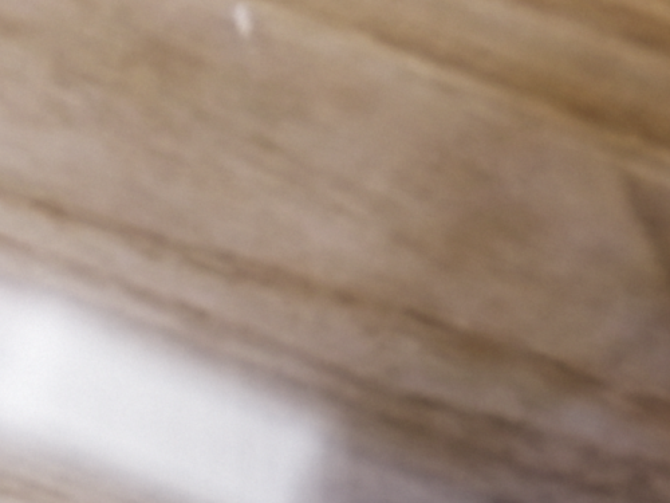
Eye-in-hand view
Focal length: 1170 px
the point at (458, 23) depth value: 0.16 m
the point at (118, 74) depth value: 0.17 m
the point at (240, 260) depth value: 0.17 m
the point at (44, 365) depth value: 0.17 m
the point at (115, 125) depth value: 0.17 m
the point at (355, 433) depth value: 0.17 m
